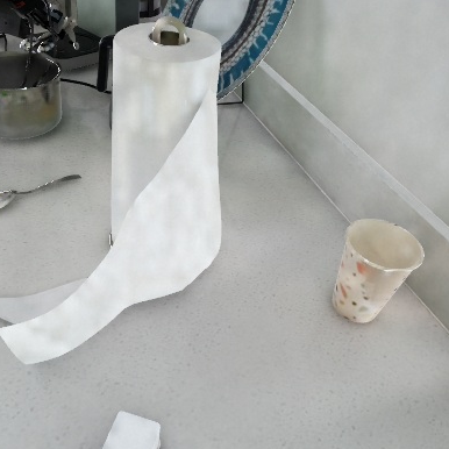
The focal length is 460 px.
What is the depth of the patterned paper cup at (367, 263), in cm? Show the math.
True size ≈ 12.8 cm
Endpoints: (333, 304), (400, 226)
Size in the image = √((400 − 333)² + (304 − 226)²) = 103 px
Distance = focal length × true size / size in the image = 460 × 12.8 / 103 = 57.2 cm
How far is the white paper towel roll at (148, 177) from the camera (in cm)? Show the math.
True size ≈ 33.8 cm
Endpoints: (53, 358), (219, 43)
Size in the image = √((219 − 53)² + (358 − 43)²) = 356 px
Distance = focal length × true size / size in the image = 460 × 33.8 / 356 = 43.7 cm
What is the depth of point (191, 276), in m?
0.55
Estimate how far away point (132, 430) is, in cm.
40.1
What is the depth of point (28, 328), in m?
0.34
